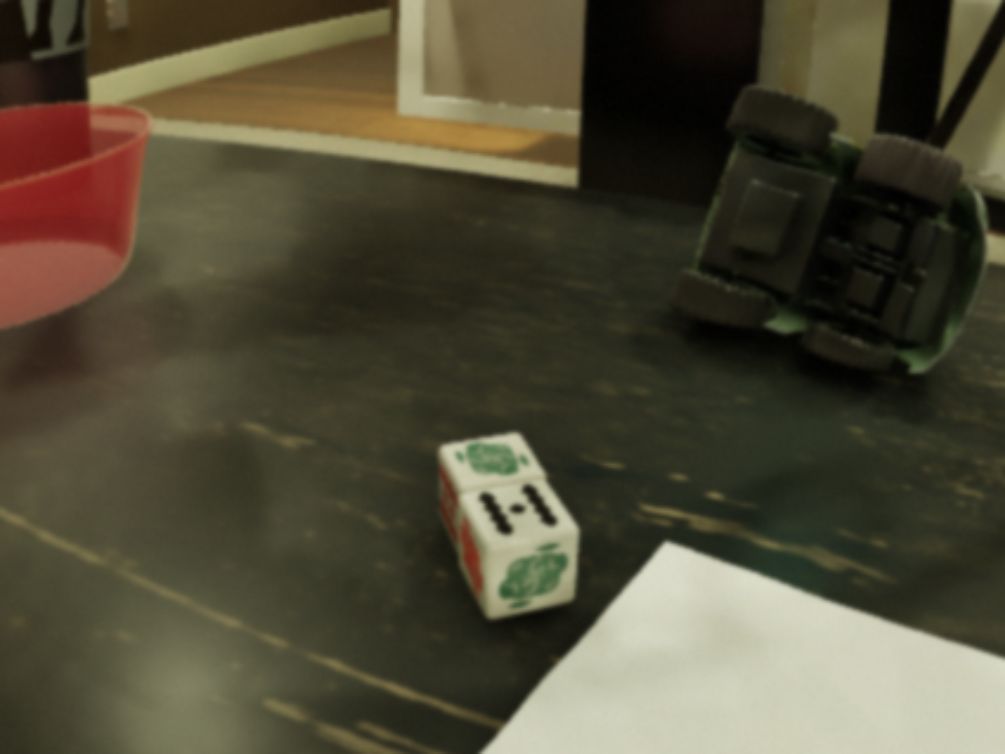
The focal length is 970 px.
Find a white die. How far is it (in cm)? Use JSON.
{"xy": [507, 542], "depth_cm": 14.9}
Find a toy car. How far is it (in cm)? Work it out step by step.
Position in the image: (871, 284)
Opposite edges: (716, 196), (983, 283)
Span in pixels = √((983 - 716)² + (283 - 196)²) = 281 px
Actual span ≈ 7.4 cm
Depth = focal length × actual span / span in pixels = 970 × 7.4 / 281 = 25.5 cm
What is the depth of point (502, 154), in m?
2.004
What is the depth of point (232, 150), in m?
0.425
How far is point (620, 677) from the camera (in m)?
0.143
